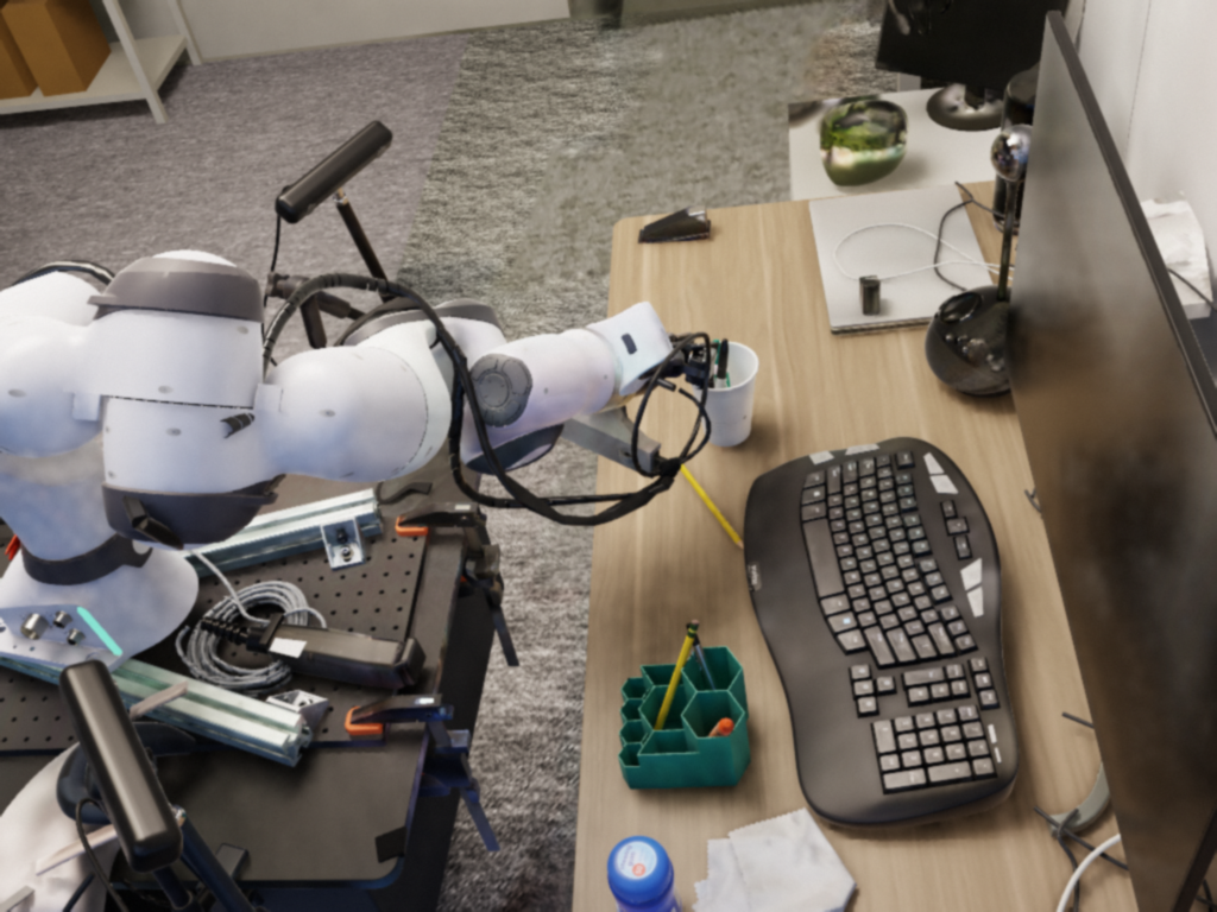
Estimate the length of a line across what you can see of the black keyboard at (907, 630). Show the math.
Real size ≈ 23.5 cm
Endpoints: (771, 658), (1001, 612)
Apparent size = sqrt((1001 - 771)^2 + (658 - 612)^2) = 235 px
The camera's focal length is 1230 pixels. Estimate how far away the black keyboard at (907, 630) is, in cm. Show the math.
Depth = focal length * real size / apparent size = 1230 * 23.5 / 235 = 123.0 cm
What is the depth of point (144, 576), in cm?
127.1
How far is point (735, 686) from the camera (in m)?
1.19
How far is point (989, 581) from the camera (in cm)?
125.5
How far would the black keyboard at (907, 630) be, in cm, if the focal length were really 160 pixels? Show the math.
Depth = focal length * real size / apparent size = 160 * 23.5 / 235 = 16.0 cm
